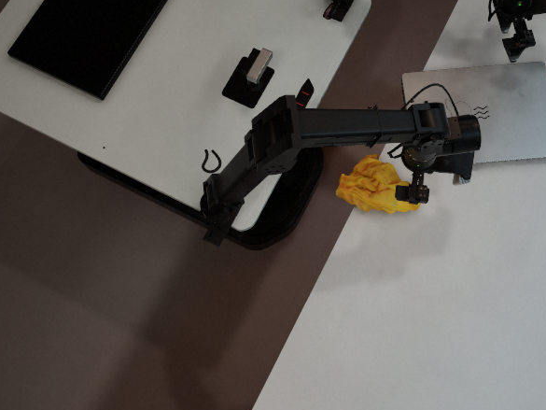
**depth from camera for the yellow rag at (380, 181)
Options: 1.23 m | 0.56 m**
1.23 m

**What depth would a depth sensor at the camera report for point (220, 271)?
Options: 0.94 m | 2.01 m | 0.44 m**
2.01 m

**Could you tell me how far apart point (301, 106) and the yellow rag at (380, 181) really are?
Options: 1.22 m | 0.57 m | 0.26 m**
0.26 m

**Camera distance of point (427, 219)?
Options: 3.13 m | 1.99 m | 1.26 m**
1.26 m

